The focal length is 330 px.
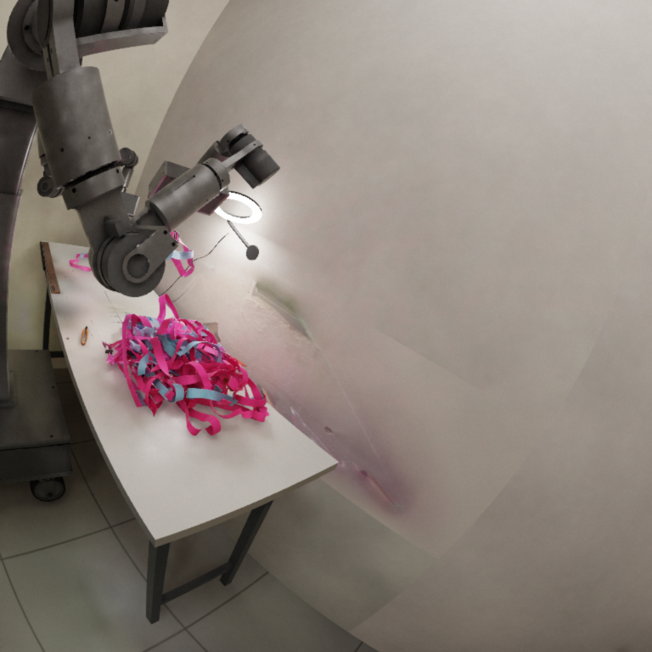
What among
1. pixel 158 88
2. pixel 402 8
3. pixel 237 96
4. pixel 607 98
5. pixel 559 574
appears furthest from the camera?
pixel 158 88

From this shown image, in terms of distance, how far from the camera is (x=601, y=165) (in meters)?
0.492

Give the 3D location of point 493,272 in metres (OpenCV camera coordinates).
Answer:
(0.362, -0.115, 0.646)

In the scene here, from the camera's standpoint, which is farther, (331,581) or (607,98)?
(331,581)

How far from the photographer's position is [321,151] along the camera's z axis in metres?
0.852

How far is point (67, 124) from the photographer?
9.68 inches

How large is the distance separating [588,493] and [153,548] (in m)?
0.953

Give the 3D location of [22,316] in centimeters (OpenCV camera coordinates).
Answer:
(-156.4, -5.0, 119.7)

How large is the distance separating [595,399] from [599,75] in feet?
2.597

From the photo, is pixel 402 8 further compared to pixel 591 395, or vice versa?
pixel 402 8

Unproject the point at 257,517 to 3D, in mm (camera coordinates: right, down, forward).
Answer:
(-182, 510, 768)

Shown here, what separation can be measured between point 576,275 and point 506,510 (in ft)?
1.842

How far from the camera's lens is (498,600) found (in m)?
0.607

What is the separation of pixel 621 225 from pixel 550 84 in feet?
1.266

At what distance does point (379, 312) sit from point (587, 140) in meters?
0.673

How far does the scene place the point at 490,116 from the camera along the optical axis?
614mm

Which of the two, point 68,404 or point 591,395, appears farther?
point 68,404

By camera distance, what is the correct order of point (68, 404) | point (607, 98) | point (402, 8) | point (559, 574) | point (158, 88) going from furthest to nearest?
point (68, 404)
point (158, 88)
point (402, 8)
point (559, 574)
point (607, 98)

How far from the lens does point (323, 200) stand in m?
0.855

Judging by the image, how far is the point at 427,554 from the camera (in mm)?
723

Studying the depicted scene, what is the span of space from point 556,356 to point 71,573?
4.954 feet

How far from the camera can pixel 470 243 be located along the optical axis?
2.194ft

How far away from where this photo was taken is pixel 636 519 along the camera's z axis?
44.2cm
